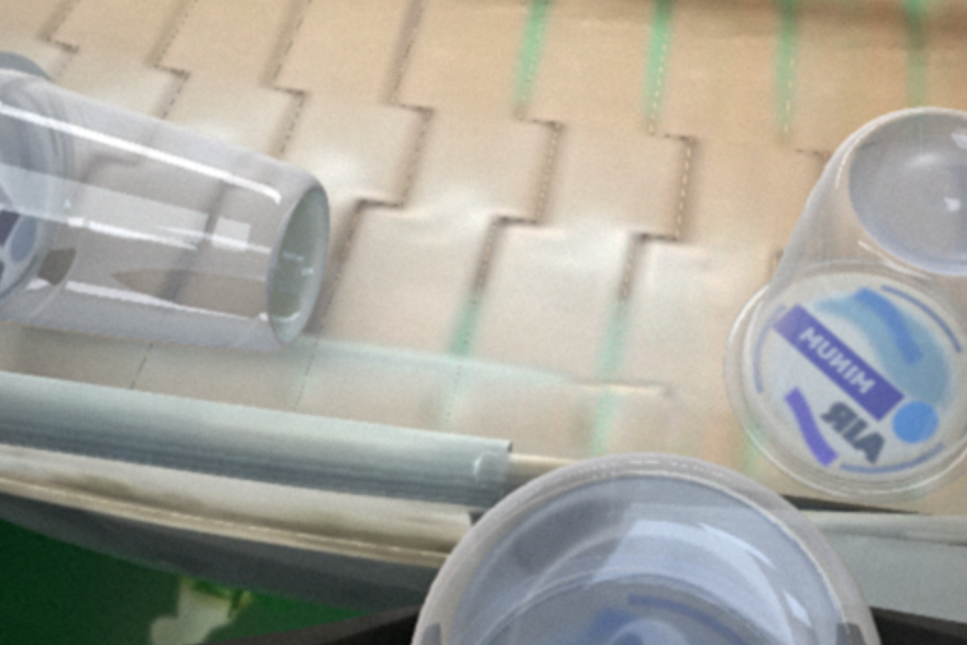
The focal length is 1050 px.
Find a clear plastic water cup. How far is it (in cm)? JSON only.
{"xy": [169, 254], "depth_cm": 22.8}
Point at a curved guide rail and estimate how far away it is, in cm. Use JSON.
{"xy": [336, 509], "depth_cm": 22.7}
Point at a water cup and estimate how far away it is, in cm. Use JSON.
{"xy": [851, 338], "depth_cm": 20.6}
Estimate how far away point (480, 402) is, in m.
0.26
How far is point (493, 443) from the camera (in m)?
0.20
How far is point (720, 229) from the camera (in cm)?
28.4
